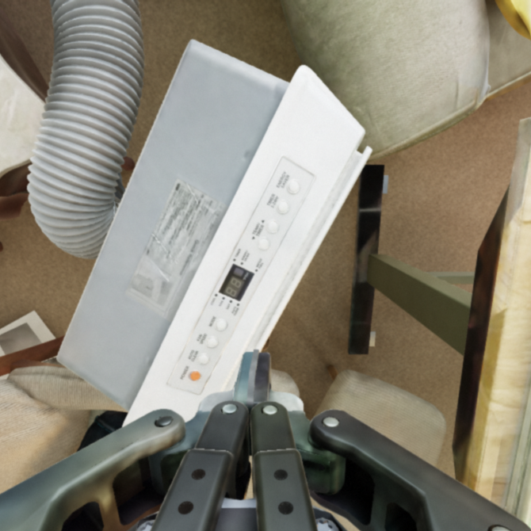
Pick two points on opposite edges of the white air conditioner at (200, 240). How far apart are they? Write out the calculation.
True span ≈ 24.1 cm
Edge pixels: (118, 205), (298, 282)
Span in the image = √((298 - 118)² + (282 - 205)²) = 196 px
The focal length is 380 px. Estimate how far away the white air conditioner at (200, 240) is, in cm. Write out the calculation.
Distance = focal length × true span / span in the image = 380 × 24.1 / 196 = 46.7 cm
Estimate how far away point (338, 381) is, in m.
1.066
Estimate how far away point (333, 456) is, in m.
0.110
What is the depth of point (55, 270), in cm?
124.6
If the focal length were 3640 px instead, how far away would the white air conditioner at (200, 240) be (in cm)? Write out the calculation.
Distance = focal length × true span / span in the image = 3640 × 24.1 / 196 = 447.6 cm
